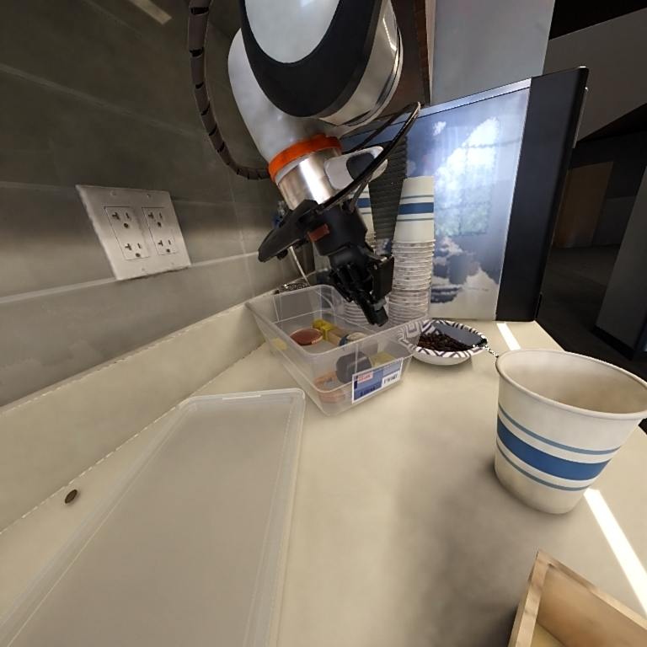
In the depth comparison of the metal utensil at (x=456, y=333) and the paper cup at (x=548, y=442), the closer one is the paper cup.
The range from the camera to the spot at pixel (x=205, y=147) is 43.4 cm.
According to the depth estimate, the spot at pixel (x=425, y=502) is 21.8 cm from the camera.
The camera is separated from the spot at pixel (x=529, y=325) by 52.4 cm.
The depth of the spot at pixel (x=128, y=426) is 32.8 cm.
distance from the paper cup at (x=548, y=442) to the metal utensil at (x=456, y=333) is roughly 27.7 cm
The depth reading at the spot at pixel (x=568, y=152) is 42.6 cm.
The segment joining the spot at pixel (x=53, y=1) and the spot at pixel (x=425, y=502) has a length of 63.8 cm.
